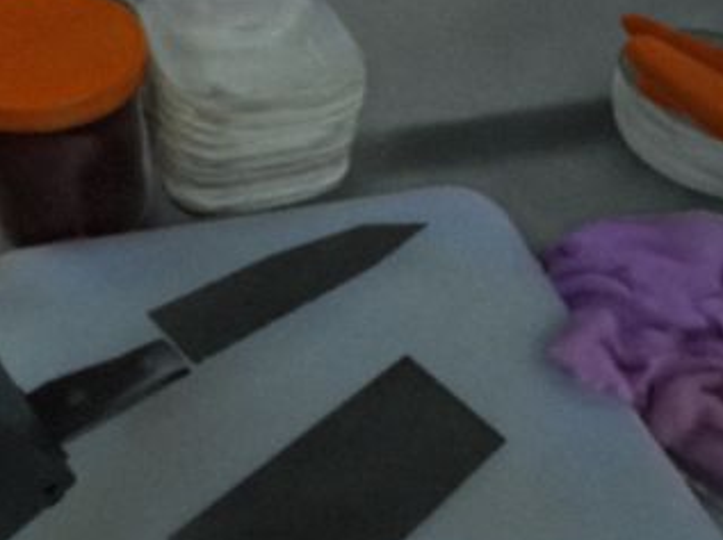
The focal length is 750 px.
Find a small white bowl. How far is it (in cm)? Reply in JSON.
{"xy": [222, 28], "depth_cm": 58.7}
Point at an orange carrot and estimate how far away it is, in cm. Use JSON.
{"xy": [664, 71], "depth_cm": 61.8}
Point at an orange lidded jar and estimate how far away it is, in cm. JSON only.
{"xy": [108, 165], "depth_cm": 50.5}
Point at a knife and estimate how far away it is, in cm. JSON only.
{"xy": [213, 306], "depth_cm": 44.1}
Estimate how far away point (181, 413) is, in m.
0.439
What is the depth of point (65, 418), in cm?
37.4
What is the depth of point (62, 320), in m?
0.483
